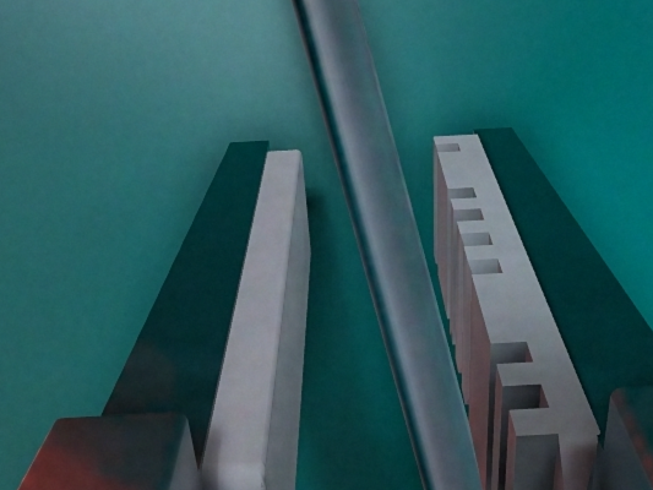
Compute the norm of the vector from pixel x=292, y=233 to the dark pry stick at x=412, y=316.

2.5 centimeters

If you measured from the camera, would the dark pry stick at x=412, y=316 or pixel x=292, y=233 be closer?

Pixel x=292, y=233

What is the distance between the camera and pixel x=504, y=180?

6.7 centimeters

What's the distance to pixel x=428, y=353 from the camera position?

8.4 centimeters

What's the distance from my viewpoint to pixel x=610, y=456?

3.6 centimeters

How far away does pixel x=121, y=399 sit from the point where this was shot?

4.4 centimeters

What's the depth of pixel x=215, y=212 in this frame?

6.5 centimeters

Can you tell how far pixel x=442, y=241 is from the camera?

7.2 centimeters

